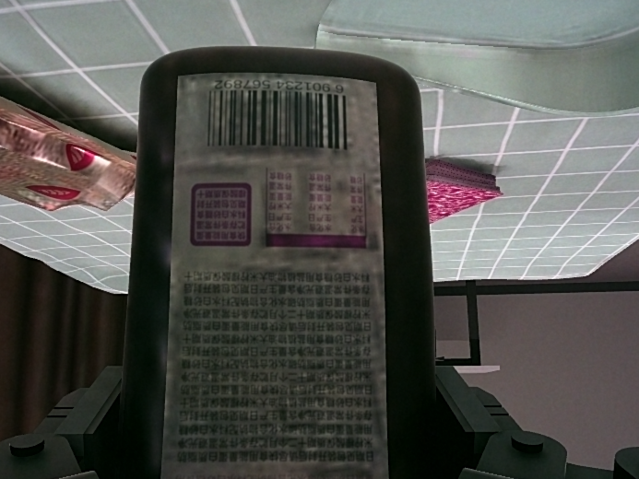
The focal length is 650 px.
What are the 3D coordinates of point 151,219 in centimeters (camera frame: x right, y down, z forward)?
(-3.3, -0.4, 12.7)

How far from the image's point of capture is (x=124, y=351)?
0.412 feet

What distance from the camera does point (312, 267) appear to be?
0.12m

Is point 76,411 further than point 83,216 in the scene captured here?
No

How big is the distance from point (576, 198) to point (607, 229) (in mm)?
119

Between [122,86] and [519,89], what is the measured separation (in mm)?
177

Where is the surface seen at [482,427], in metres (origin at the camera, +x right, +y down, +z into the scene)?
(0.028, 0.033, 0.114)

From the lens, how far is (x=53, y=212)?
512 millimetres

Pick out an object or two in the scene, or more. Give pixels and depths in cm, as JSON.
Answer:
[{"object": "dark brown bottle", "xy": [222, 379], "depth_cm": 11.9}]

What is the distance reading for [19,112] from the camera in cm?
30.2

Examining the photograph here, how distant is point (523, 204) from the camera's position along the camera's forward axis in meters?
0.50

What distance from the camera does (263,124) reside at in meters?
0.13

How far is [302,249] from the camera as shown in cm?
12.5

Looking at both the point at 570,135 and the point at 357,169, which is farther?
the point at 570,135

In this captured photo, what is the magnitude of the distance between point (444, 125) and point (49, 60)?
199 mm

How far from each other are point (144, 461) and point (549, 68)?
0.739 feet

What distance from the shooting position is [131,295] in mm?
127

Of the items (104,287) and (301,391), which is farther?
(104,287)
